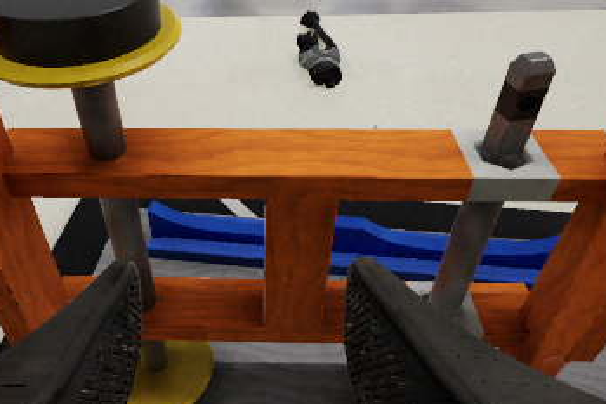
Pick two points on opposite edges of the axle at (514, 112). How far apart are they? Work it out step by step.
Physical size ≈ 2.9 cm
Opposite edges: (495, 164), (538, 52)
Size in the image = √((538 − 495)² + (164 − 52)²) = 120 px
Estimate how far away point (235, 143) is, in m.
0.14
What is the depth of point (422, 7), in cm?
51.4
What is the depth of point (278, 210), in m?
0.13
